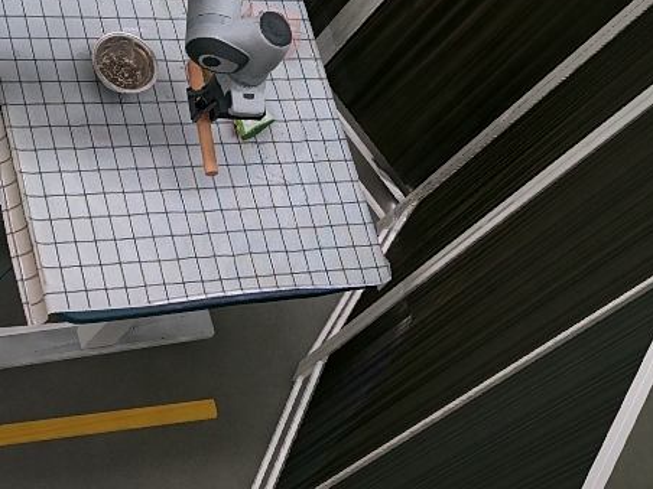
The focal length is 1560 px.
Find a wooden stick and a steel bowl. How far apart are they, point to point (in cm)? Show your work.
Wooden stick: at (208, 170), depth ≈ 292.6 cm
Steel bowl: at (119, 43), depth ≈ 302.4 cm
Gap across the image ≈ 30.9 cm
Depth gap = 302.4 - 292.6 = 9.8 cm
Straight-line distance = sqrt(gap across the image^2 + depth gap^2) = sqrt(30.9^2 + 9.8^2) = 32.4 cm
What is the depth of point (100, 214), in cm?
287.8
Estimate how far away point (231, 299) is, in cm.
293.6
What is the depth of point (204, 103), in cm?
291.8
